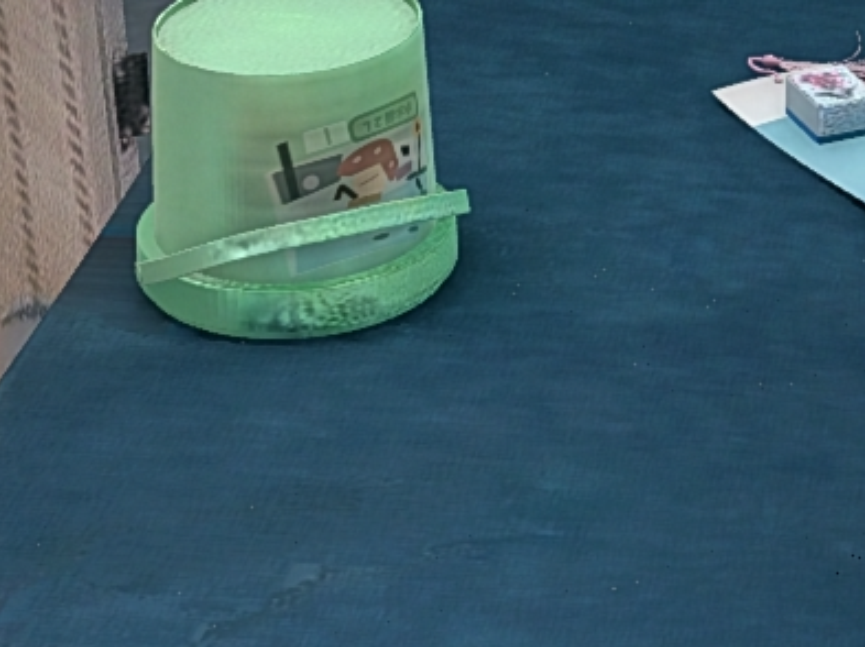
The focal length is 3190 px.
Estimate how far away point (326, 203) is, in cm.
140.7
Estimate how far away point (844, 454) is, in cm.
131.3
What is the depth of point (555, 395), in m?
1.372
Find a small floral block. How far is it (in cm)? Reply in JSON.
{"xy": [826, 113], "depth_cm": 155.6}
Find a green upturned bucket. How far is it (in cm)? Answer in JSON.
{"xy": [344, 170], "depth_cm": 140.2}
